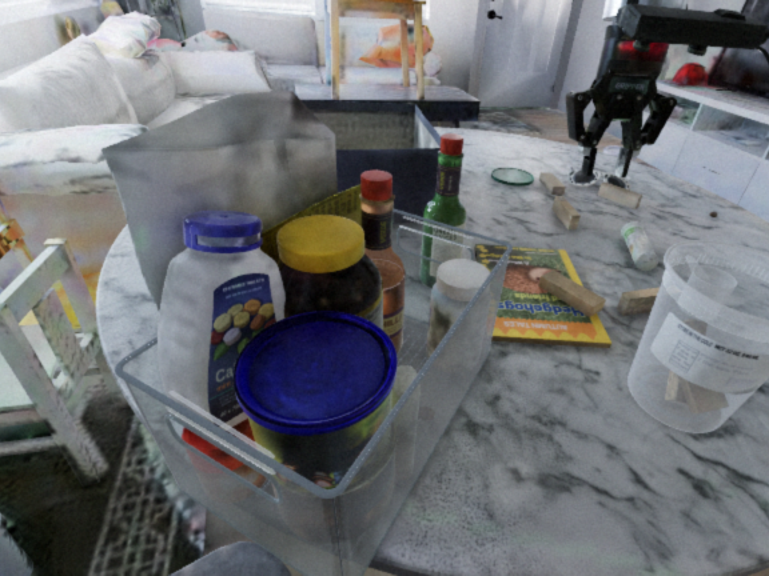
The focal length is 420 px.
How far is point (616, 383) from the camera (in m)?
0.41
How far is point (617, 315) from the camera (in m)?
0.50
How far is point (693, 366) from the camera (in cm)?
32.5
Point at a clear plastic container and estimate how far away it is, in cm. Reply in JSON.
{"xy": [721, 360], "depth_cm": 31.0}
